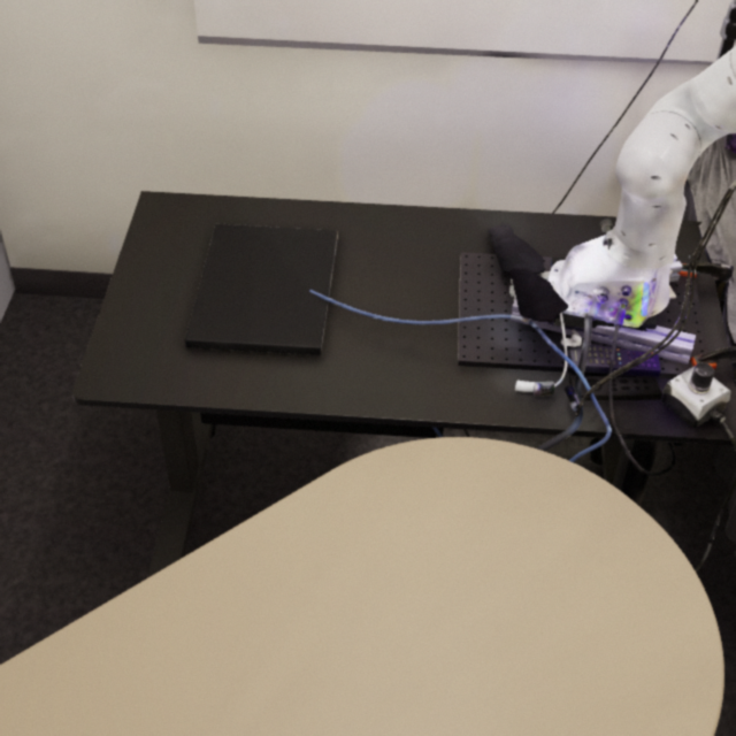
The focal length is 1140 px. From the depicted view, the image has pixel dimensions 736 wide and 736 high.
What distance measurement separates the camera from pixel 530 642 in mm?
1659

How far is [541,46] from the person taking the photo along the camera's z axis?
2577mm

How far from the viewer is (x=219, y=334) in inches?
82.32

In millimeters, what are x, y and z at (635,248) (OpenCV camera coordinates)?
(464, -207, 1981)

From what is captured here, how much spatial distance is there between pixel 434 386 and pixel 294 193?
3.483 feet

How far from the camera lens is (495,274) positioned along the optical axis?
2.23 m

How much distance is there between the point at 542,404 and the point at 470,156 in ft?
3.24

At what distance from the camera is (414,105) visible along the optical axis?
106.92 inches

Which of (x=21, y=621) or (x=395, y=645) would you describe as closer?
(x=395, y=645)

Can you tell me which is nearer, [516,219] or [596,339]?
[596,339]

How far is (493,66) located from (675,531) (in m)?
1.17

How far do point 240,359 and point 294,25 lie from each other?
3.019 ft

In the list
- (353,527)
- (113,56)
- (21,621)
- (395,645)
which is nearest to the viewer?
(395,645)

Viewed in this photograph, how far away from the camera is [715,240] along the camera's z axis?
231.0 centimetres

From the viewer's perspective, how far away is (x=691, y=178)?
2.49 meters

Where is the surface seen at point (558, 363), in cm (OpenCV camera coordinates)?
(34.4, -0.7, 206.1)

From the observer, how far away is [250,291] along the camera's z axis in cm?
217.3

